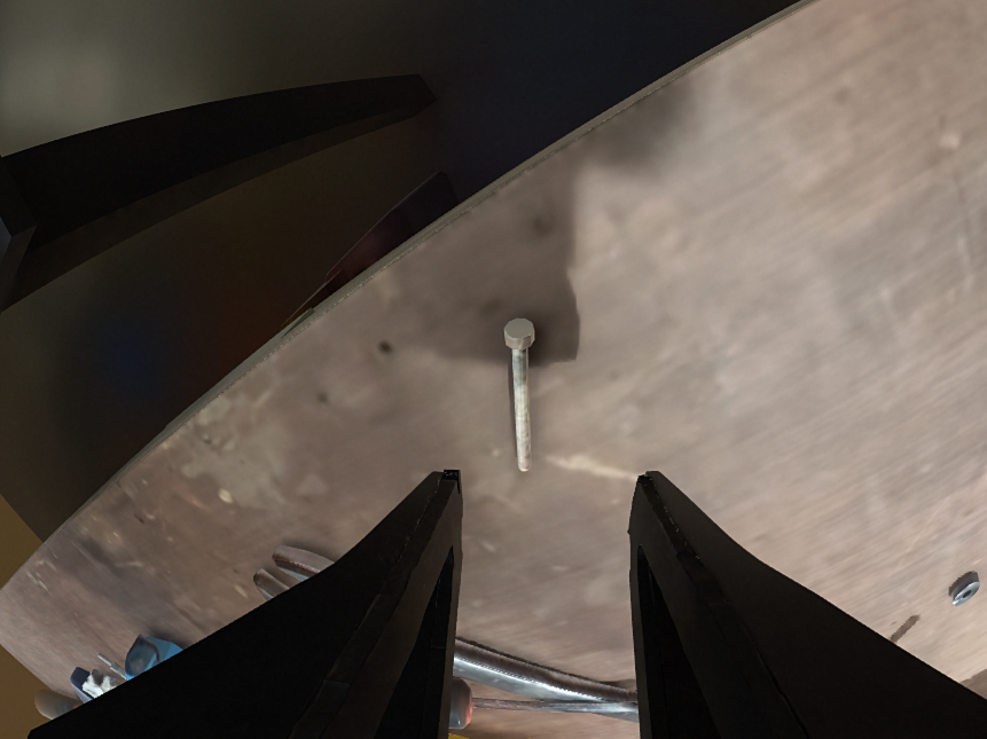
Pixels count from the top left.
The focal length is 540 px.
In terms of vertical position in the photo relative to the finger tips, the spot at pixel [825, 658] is further down.
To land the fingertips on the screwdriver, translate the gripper 3.7 centimetres to the left, 15.5 centimetres down and 1.6 centimetres forward.
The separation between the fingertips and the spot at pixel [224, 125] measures 38.8 centimetres.
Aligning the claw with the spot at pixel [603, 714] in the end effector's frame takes 2.4 centimetres to the right and 17.9 centimetres down.
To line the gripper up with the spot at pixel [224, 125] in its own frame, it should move 24.5 centimetres to the left and 4.9 centimetres up.
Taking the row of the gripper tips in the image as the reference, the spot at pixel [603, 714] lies below it.
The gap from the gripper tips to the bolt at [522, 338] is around 3.5 centimetres.
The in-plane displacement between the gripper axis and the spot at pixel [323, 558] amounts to 7.9 centimetres to the left and 7.8 centimetres down.
